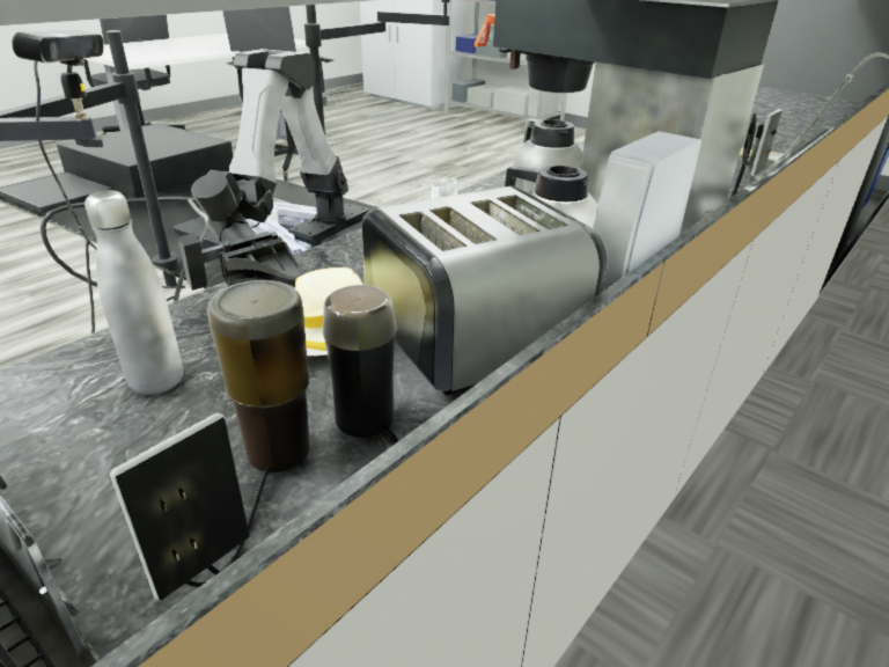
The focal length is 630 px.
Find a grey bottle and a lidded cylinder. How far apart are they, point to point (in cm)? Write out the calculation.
Grey bottle: pixel (125, 314), depth ≈ 74.6 cm
Lidded cylinder: pixel (368, 378), depth ≈ 71.0 cm
Offset in the image plane ≈ 30.3 cm
Depth offset = 74.6 − 71.0 = 3.6 cm
Straight-line distance = √(offset in the image plane² + depth offset²) = √(30.3² + 3.6²) = 30.5 cm
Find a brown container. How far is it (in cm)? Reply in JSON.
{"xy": [250, 366], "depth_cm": 61.4}
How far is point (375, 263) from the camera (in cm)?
90.0
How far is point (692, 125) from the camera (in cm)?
107.1
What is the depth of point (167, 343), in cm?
79.5
